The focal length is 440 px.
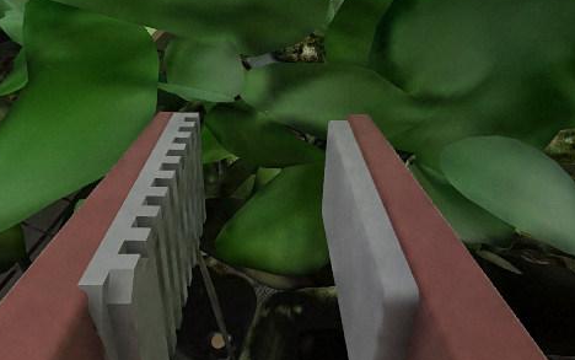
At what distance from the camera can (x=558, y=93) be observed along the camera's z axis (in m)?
0.093

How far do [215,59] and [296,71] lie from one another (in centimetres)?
1.7

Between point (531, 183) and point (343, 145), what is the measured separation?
2.9 centimetres

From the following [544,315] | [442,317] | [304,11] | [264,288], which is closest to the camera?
[442,317]

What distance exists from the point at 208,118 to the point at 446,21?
0.059m

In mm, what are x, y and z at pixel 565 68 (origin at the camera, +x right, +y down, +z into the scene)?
(59, -24, 95)

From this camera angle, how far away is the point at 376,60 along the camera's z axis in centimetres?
10.7

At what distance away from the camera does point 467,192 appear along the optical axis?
0.072 metres

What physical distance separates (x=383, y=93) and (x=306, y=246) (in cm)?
4.0

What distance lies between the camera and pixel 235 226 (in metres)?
0.111

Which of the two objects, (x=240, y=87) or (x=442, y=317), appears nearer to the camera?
(x=442, y=317)

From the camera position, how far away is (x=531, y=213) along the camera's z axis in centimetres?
6.6

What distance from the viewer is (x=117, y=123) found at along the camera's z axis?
0.257 ft

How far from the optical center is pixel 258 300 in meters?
0.176

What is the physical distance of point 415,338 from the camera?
3.8cm

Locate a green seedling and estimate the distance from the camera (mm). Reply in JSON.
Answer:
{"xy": [476, 168], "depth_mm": 72}

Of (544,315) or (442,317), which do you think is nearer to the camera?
(442,317)

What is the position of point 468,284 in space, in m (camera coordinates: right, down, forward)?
(0.015, 0.009, 0.038)
